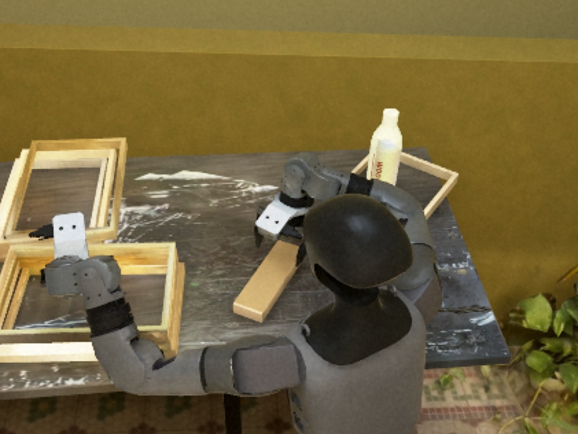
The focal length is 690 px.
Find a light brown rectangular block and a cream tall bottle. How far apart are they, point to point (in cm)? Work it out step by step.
Light brown rectangular block: pixel (286, 256), depth ≈ 135.8 cm
Cream tall bottle: pixel (387, 144), depth ≈ 137.0 cm
Gap across the image ≈ 30.1 cm
Depth gap = 137.0 − 135.8 = 1.2 cm
Total distance = √(gap across the image² + depth gap²) = √(30.1² + 1.2²) = 30.1 cm
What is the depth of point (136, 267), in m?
1.330
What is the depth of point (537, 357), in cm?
204.7
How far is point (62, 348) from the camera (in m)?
1.160
